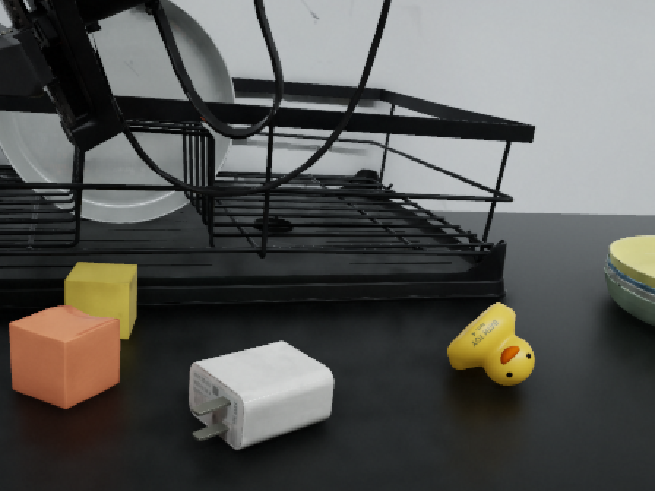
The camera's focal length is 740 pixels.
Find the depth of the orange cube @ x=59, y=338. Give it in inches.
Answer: About 13.1 in.
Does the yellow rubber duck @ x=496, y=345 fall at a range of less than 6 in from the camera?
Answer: No.
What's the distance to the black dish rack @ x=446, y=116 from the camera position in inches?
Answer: About 25.1 in.
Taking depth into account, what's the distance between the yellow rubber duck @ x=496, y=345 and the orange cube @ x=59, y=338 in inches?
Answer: About 8.7 in.
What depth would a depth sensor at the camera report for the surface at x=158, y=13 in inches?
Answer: About 12.3 in.
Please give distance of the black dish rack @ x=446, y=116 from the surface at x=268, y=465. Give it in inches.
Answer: About 16.0 in.
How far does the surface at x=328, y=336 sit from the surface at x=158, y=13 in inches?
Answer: About 8.6 in.
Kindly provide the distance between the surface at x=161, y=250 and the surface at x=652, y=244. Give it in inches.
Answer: About 16.3 in.
